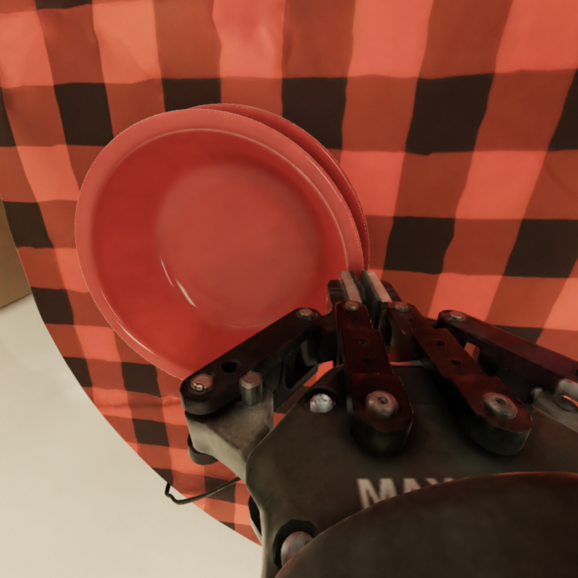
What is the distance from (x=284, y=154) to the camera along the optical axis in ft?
0.486

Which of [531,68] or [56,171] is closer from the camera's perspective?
[531,68]

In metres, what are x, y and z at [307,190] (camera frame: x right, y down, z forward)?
(0.010, -0.055, 0.183)

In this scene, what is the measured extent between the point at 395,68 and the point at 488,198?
0.322ft

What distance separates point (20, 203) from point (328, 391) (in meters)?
0.319

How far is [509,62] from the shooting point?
0.588ft

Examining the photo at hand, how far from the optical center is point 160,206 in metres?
0.214

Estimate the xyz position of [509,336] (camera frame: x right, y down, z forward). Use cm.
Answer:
(7.4, 1.6, 10.9)

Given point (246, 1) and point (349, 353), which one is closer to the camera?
point (349, 353)

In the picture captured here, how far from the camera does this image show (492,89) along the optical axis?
186 mm

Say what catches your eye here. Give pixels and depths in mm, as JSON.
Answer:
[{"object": "black power cord", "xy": [204, 496], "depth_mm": 384}]

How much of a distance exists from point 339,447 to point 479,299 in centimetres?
21.2

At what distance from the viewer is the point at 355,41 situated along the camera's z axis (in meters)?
0.188

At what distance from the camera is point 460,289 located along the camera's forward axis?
23.8 centimetres

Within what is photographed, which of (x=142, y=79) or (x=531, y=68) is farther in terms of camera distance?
(x=142, y=79)

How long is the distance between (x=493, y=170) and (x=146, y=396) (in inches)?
14.55

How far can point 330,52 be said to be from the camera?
0.630 feet

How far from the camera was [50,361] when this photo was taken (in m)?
0.654
